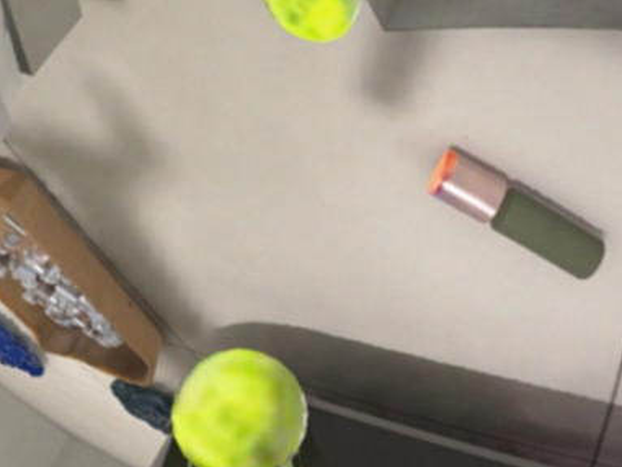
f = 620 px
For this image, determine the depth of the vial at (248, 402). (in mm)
86 mm
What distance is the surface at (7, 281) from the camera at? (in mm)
657 mm
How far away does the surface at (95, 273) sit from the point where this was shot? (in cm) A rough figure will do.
51 cm
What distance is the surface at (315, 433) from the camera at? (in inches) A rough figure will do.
15 in
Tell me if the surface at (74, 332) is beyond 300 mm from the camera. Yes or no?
yes
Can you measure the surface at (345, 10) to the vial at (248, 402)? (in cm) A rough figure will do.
7 cm
